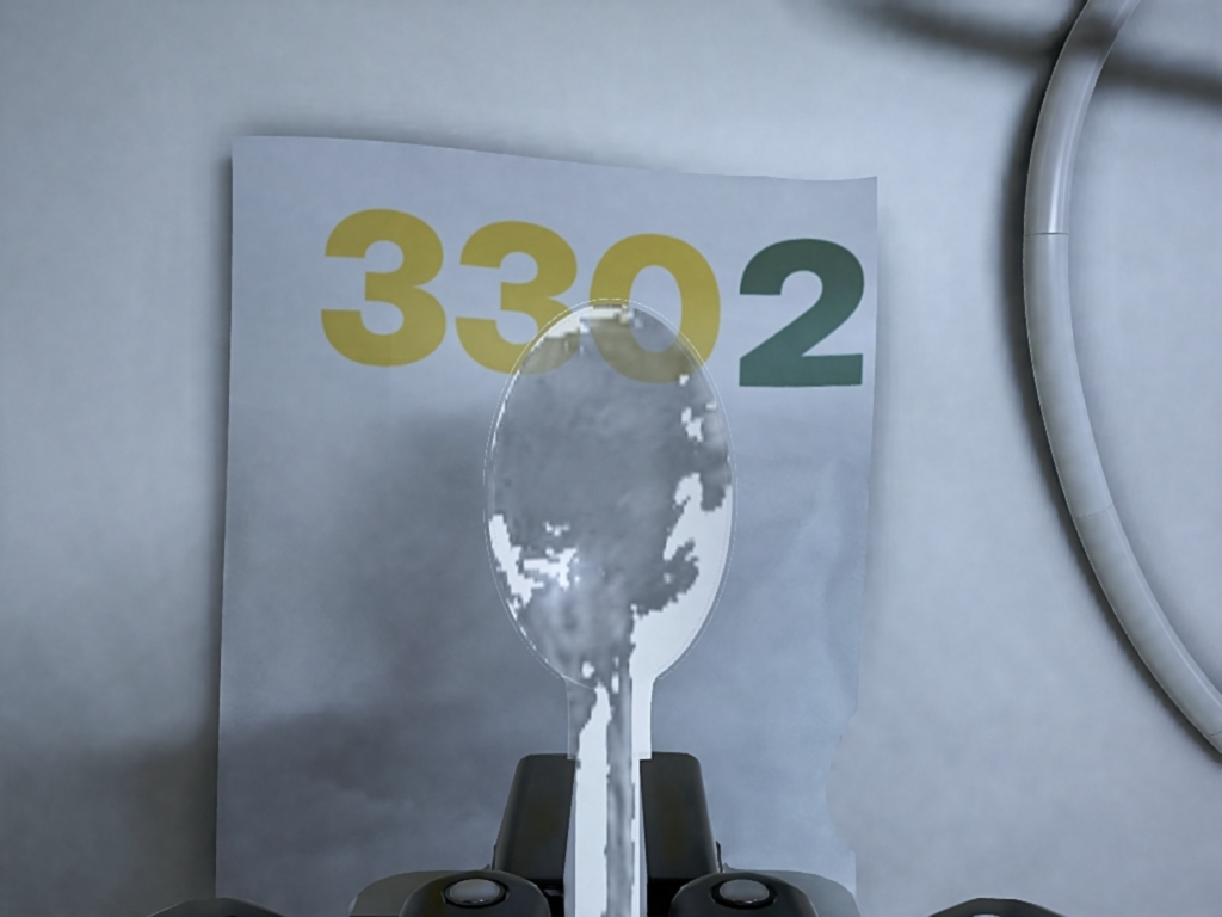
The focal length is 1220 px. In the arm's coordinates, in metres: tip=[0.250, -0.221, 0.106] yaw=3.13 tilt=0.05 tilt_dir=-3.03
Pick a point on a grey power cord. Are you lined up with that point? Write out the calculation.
Grey power cord: at (1097, 22)
Spot straight below the gripper: (589, 663)
Error right in the picture ≈ 0.093 m
Error up in the picture ≈ 0.117 m
Picture right, in the arm's axes = (cos(yaw), sin(yaw)) = (cos(3.13), sin(3.13)) = (-1.000, 0.012)
Picture up, in the arm's axes = (-sin(yaw), cos(yaw)) = (-0.012, -1.000)
Move = error right · picture right + error up · picture up = 0.093 · (-1.000, 0.012) + 0.117 · (-0.012, -1.000) = (-0.094, -0.116) m
Target = tip + move = (0.250, -0.221) + (-0.094, -0.116) = (0.156, -0.337) m
Length of the move = √((-0.094)² + (-0.116)²) = 0.149 m
Lined up (within 0.02 m)? 0.149 ≥ 0.02, so no
